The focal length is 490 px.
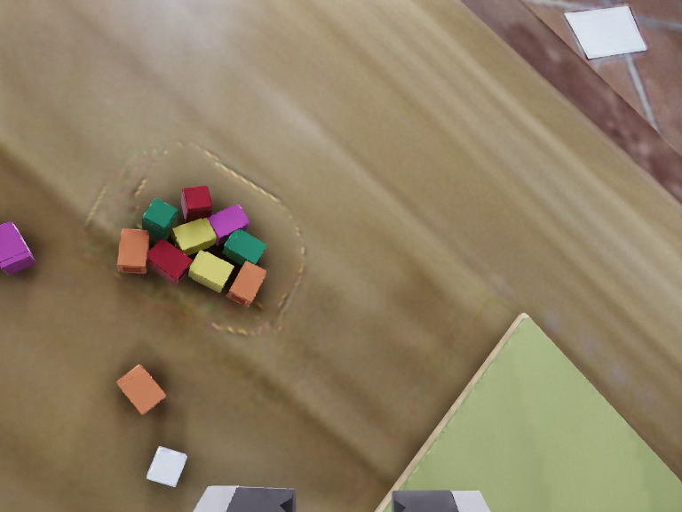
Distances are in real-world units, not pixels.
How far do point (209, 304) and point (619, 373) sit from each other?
0.541 feet

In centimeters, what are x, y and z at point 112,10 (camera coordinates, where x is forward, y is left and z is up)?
(17.3, 8.0, 8.6)

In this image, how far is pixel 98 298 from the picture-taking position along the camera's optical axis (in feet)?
0.471

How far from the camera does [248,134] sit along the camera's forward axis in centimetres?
17.6

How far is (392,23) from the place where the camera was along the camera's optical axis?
0.216 m

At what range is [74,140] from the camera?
0.155m

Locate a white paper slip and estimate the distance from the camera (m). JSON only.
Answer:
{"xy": [603, 34], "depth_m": 1.083}

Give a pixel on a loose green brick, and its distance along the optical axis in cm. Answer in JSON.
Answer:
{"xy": [156, 213], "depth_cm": 14.4}

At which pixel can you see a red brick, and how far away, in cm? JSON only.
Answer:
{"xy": [169, 263], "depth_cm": 14.5}

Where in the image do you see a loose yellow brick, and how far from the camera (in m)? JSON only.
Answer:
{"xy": [188, 236], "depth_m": 0.149}

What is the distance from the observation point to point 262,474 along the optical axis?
14.4 cm

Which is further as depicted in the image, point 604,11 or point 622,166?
point 604,11

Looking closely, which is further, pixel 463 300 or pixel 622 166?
pixel 622 166

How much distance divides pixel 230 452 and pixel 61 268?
0.237 ft

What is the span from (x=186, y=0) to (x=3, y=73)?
0.068 meters

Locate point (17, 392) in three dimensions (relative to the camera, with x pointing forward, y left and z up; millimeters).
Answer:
(130, 85, -36)

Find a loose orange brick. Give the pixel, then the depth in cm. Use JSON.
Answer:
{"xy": [137, 240], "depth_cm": 14.4}

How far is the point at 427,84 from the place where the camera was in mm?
213

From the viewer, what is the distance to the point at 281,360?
156 mm

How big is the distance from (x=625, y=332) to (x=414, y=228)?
10.4 centimetres

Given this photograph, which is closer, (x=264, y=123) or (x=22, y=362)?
(x=22, y=362)

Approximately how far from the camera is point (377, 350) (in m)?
0.168
